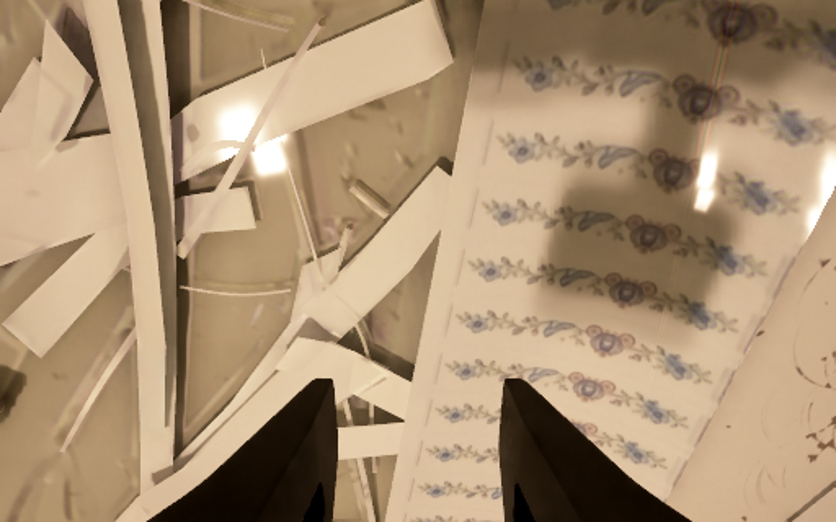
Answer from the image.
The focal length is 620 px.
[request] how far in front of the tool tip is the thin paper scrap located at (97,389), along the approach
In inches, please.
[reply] approximately 4.1 inches
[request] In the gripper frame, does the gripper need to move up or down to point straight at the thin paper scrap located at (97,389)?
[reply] down
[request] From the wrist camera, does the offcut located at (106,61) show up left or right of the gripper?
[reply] left
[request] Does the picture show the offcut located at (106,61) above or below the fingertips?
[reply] above
